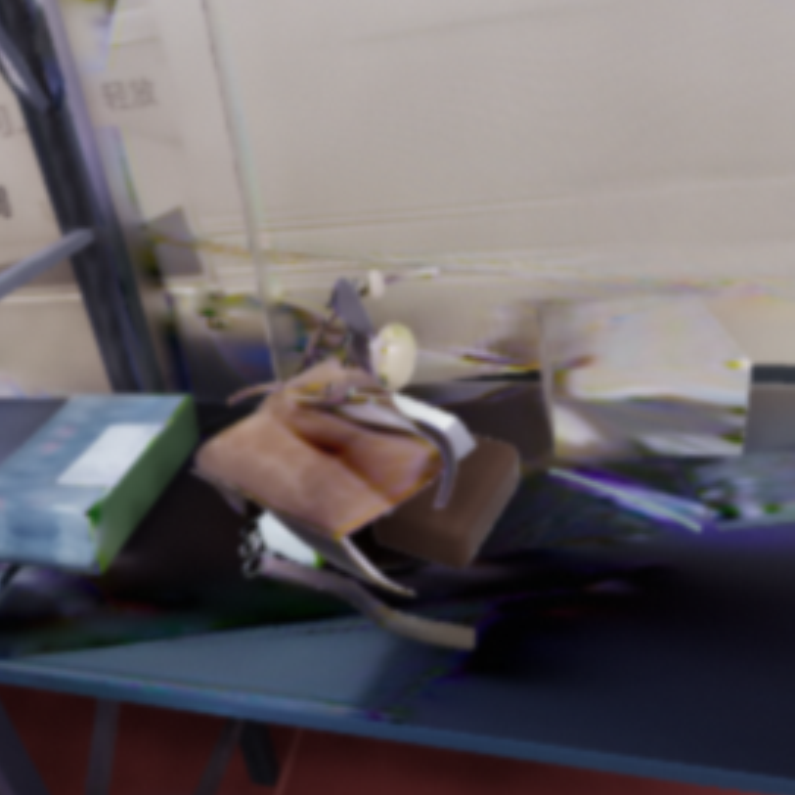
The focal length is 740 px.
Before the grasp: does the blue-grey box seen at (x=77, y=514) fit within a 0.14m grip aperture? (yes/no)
No.

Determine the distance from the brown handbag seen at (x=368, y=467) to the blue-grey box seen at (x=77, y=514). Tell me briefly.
They're about 0.268m apart.

